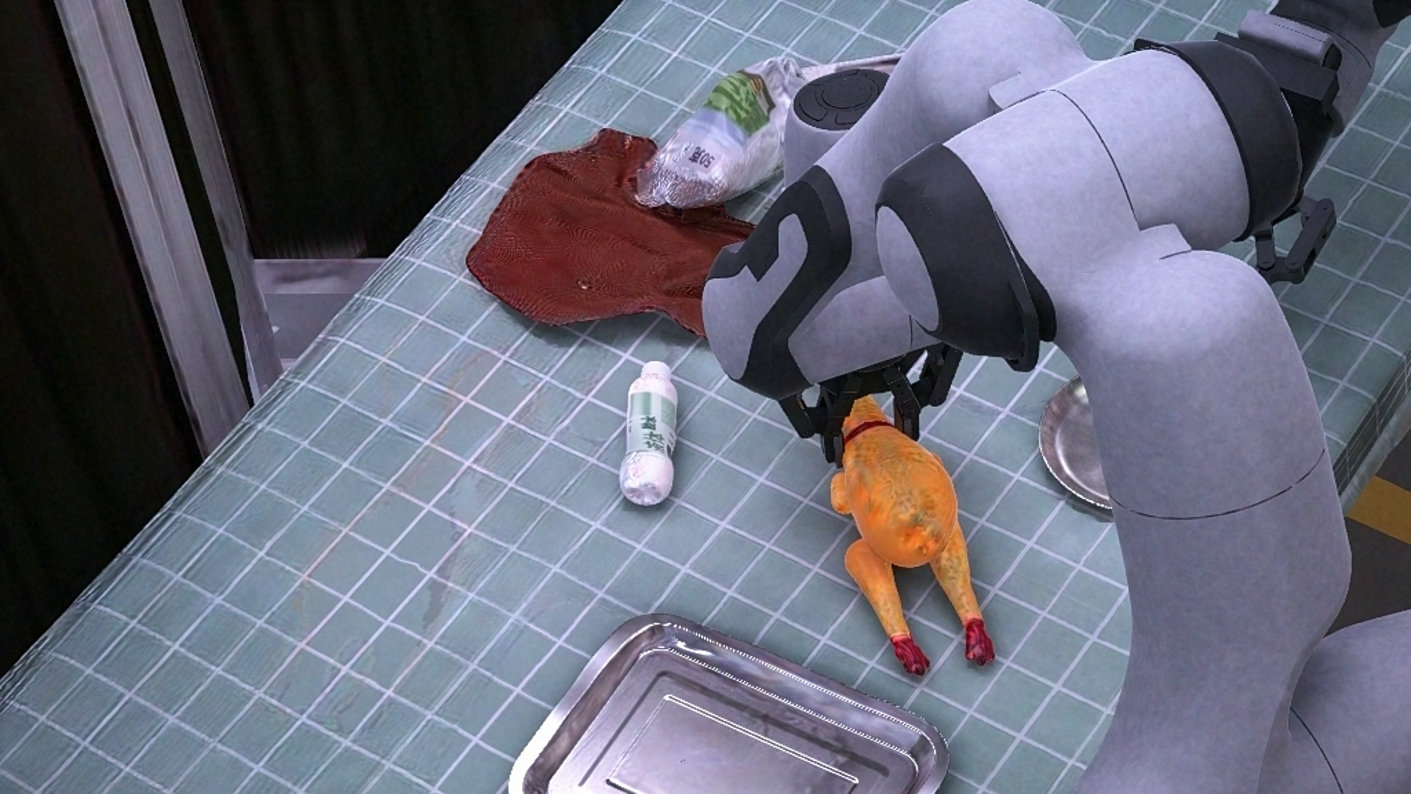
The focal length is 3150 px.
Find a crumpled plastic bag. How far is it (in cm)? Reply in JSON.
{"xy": [753, 148], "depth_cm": 240.3}
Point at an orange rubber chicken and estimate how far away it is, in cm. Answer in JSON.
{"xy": [881, 473], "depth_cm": 214.7}
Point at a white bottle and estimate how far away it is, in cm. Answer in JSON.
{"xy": [653, 407], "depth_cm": 225.2}
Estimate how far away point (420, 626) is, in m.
2.187
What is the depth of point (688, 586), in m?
2.187
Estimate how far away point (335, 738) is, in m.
2.132
